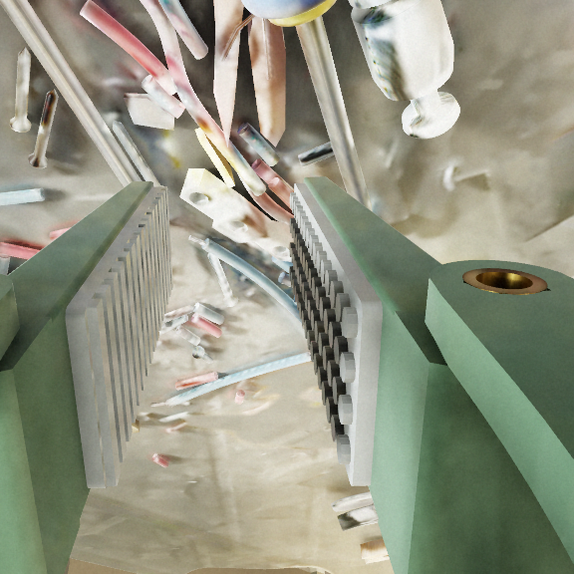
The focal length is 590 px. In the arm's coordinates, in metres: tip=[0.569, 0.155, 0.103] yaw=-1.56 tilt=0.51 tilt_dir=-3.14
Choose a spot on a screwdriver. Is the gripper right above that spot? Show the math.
Screwdriver: pixel (322, 67)
Where the gripper would land: (229, 122)
Gap right in the image: about 0.019 m
Gap up in the image: about 0.024 m
Image right, in the arm's axes = (cos(yaw), sin(yaw)) = (cos(-1.56), sin(-1.56)) = (0.011, -1.000)
Image up, in the arm's axes = (-sin(yaw), cos(yaw)) = (1.000, 0.011)
Move = gap right * image right + gap up * image up = 0.019 * (0.011, -1.000) + 0.024 * (1.000, 0.011) = (0.024, -0.019) m
Target = tip + move = (0.569, 0.155) + (0.024, -0.019) = (0.593, 0.136) m
Length of the move = sqrt(0.024^2 + (-0.019)^2) = 0.031 m
Lined up (within 0.02 m)? 0.031 >= 0.02, so no
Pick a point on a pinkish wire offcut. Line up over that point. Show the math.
Pinkish wire offcut: pixel (177, 75)
Where the gripper would land: (229, 122)
Gap right in the image: about -0.011 m
Gap up in the image: about 0.016 m
Image right, in the arm's axes = (cos(yaw), sin(yaw)) = (cos(-1.56), sin(-1.56)) = (0.011, -1.000)
Image up, in the arm's axes = (-sin(yaw), cos(yaw)) = (1.000, 0.011)
Move = gap right * image right + gap up * image up = -0.011 * (0.011, -1.000) + 0.016 * (1.000, 0.011) = (0.016, 0.011) m
Target = tip + move = (0.569, 0.155) + (0.016, 0.011) = (0.585, 0.166) m
Length of the move = sqrt(0.016^2 + 0.011^2) = 0.019 m
Lined up before the move (within 0.02 m)? 0.019 < 0.02, so yes
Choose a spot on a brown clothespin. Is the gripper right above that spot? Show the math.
Brown clothespin: pixel (269, 100)
Where the gripper would land: (229, 122)
Gap right in the image: about 0.010 m
Gap up in the image: about 0.012 m
Image right, in the arm's axes = (cos(yaw), sin(yaw)) = (cos(-1.56), sin(-1.56)) = (0.011, -1.000)
Image up, in the arm's axes = (-sin(yaw), cos(yaw)) = (1.000, 0.011)
Move = gap right * image right + gap up * image up = 0.010 * (0.011, -1.000) + 0.012 * (1.000, 0.011) = (0.012, -0.010) m
Target = tip + move = (0.569, 0.155) + (0.012, -0.010) = (0.581, 0.145) m
Length of the move = sqrt(0.012^2 + (-0.010)^2) = 0.016 m
Lined up (within 0.02 m)? 0.016 < 0.02, so yes
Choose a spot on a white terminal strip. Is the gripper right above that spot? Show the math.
White terminal strip: pixel (263, 231)
Where the gripper would land: (229, 122)
Gap right in the image: about 0.010 m
Gap up in the image: about -0.030 m
Image right, in the arm's axes = (cos(yaw), sin(yaw)) = (cos(-1.56), sin(-1.56)) = (0.011, -1.000)
Image up, in the arm's axes = (-sin(yaw), cos(yaw)) = (1.000, 0.011)
Move = gap right * image right + gap up * image up = 0.010 * (0.011, -1.000) + (-0.030) * (1.000, 0.011) = (-0.030, -0.010) m
Target = tip + move = (0.569, 0.155) + (-0.030, -0.010) = (0.539, 0.145) m
Length of the move = sqrt((-0.030)^2 + (-0.010)^2) = 0.032 m
Lined up (within 0.02 m)? 0.032 >= 0.02, so no
